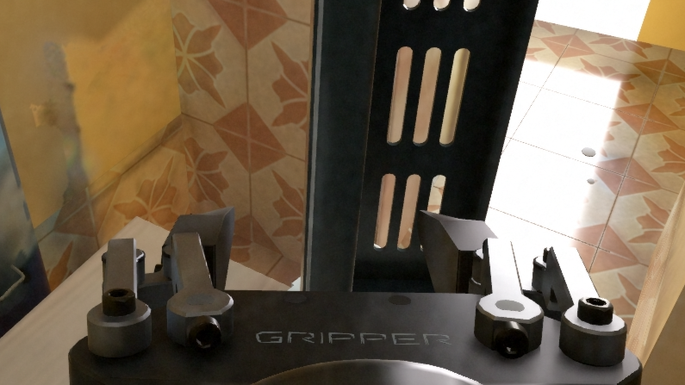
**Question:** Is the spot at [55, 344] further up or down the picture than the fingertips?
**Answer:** Down

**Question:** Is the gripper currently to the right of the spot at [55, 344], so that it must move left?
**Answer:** Yes

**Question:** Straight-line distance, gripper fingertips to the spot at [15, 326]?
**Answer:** 436 millimetres

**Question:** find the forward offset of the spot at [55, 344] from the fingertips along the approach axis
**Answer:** 301 millimetres

